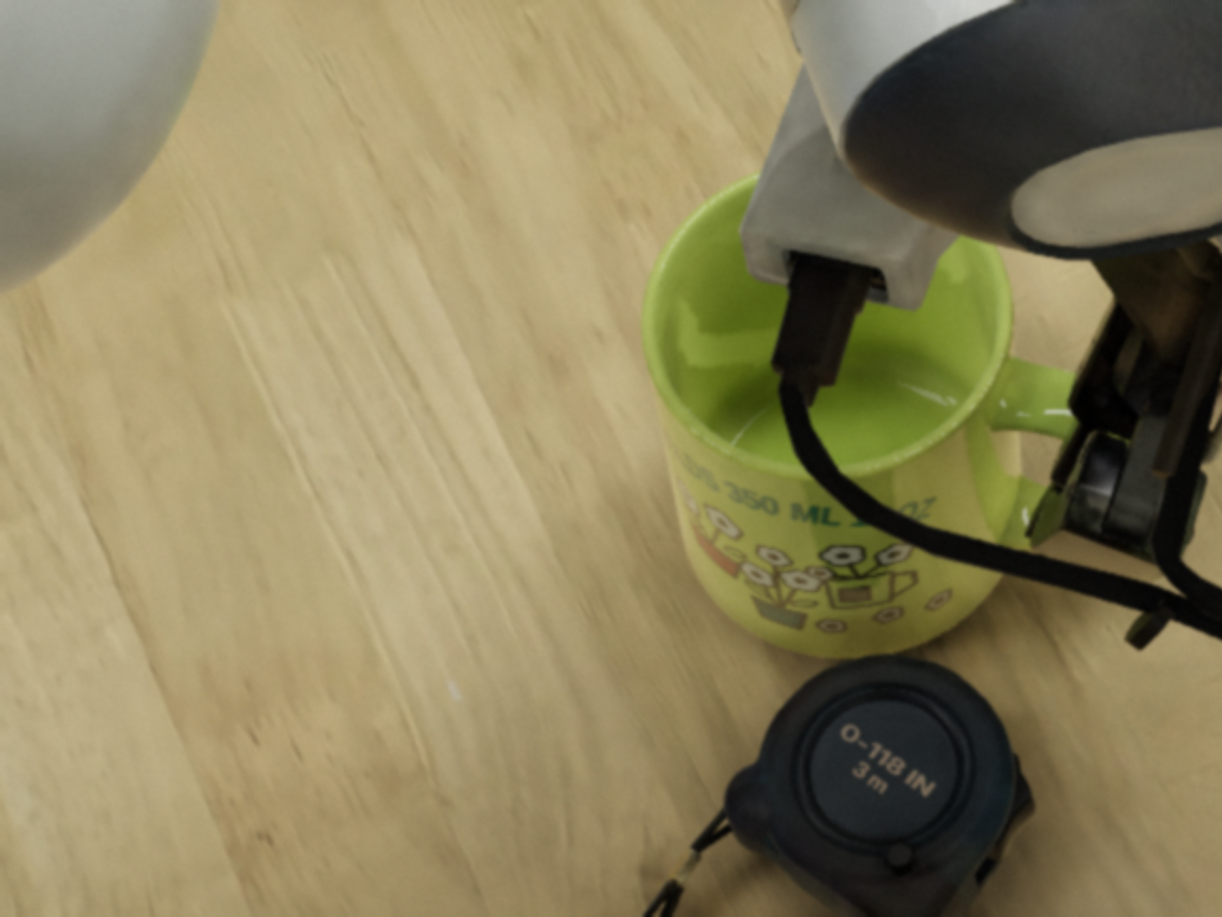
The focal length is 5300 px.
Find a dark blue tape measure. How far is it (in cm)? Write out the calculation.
Location: (911, 763)
Edges: (753, 762), (967, 909)
Apparent span = sqrt((967 - 753)^2 + (909 - 762)^2) = 260 px
Real span: about 6.1 cm
Depth = focal length * real span / apparent span = 5300 * 6.1 / 260 = 124.3 cm
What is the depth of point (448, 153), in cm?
136.2
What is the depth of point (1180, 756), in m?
1.267
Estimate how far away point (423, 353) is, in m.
1.334
